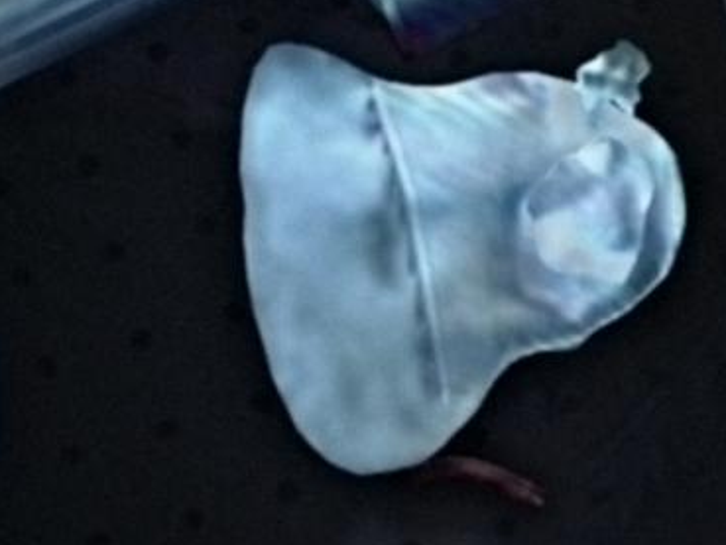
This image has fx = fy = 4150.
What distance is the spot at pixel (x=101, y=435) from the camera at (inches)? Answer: 42.4
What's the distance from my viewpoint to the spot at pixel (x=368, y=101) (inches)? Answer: 42.9
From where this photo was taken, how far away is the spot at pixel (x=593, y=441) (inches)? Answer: 42.2
